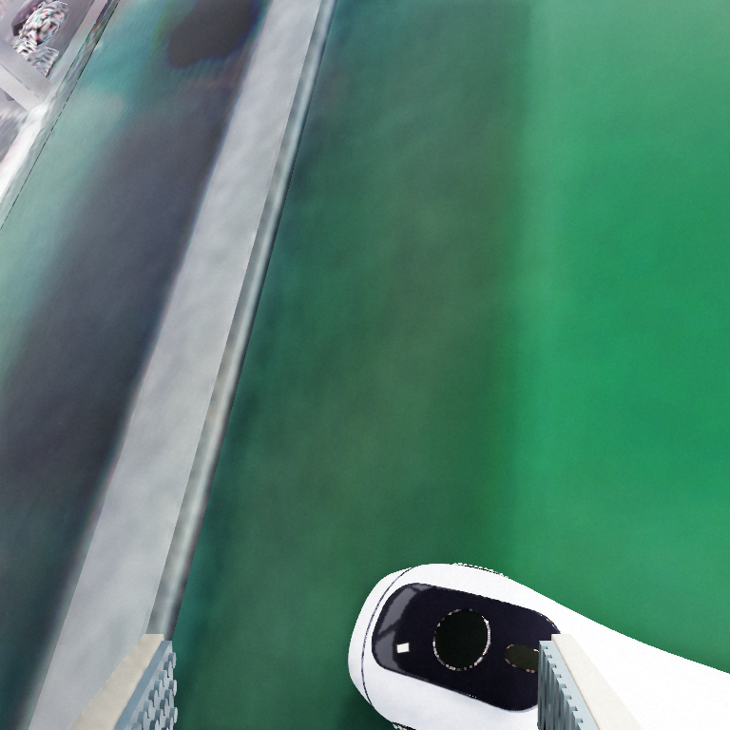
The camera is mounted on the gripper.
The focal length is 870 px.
Prompt: What left-right and up-down translation of the end effector aligns it with the point at <459, 727>, leaving depth alone?
1: left by 4 cm, down by 9 cm
2: right by 4 cm, down by 9 cm
3: left by 4 cm, up by 9 cm
4: right by 4 cm, up by 9 cm
Response: 2: right by 4 cm, down by 9 cm

Prompt: Teleop check — nudging the hand 70 cm forward, would it still be short of the point at <336, 471>?
1: No
2: Yes
Response: 1: No

Prompt: Give the lateral move that would center the gripper on the point at <547, 491>.
1: left by 9 cm
2: right by 9 cm
Response: 2: right by 9 cm

Prompt: hand lined up w/ the point at <336, 471> to within 2 cm?
1: Yes
2: No
Response: 2: No

Prompt: What forward advance puts the fingertips level with the point at <547, 491>?
1: 24 cm
2: 16 cm
Response: 1: 24 cm

Prompt: What is the remaining forward travel for the fingers to reach the point at <459, 727>?
1: 14 cm
2: 27 cm
Response: 1: 14 cm

